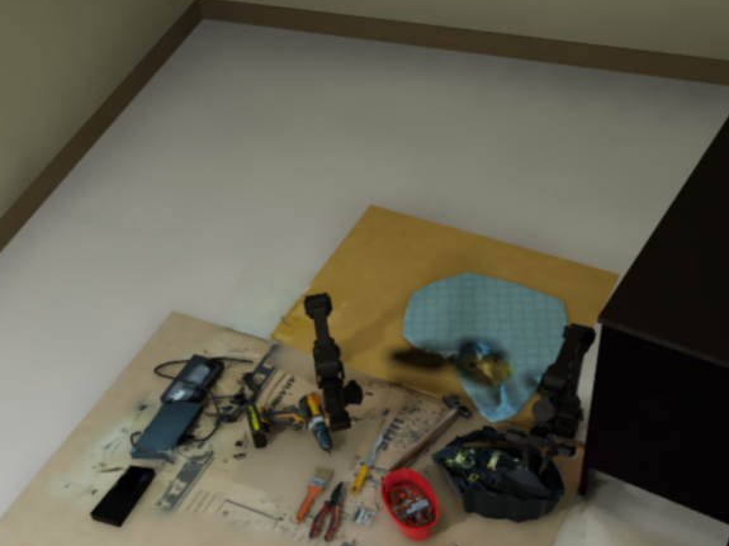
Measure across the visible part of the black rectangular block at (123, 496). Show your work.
Physical span: about 22.3 cm
Endpoints: (102, 522), (148, 467)
Span in the image = sqrt((148 - 102)^2 + (522 - 467)^2) = 72 px
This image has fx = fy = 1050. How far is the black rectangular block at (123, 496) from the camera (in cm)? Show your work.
Distance = focal length * physical span / span in the image = 1050 * 22.3 / 72 = 325.2 cm
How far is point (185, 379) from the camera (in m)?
3.495
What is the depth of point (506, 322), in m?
3.515
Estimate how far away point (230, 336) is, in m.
3.646
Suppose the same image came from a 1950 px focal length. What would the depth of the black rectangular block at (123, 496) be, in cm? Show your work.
Distance = focal length * physical span / span in the image = 1950 * 22.3 / 72 = 604.0 cm
